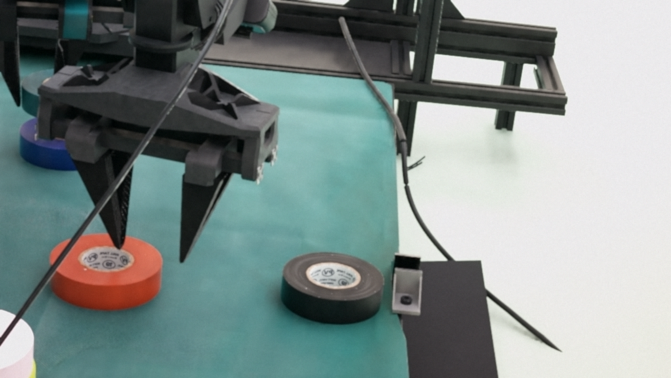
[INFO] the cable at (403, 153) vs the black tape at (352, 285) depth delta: 27 centimetres
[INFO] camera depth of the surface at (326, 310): 95 centimetres
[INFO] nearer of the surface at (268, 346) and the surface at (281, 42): The surface at (268, 346)
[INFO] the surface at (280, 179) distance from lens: 116 centimetres
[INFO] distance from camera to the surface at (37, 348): 89 centimetres
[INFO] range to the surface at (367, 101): 135 centimetres
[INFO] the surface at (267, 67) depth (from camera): 140 centimetres
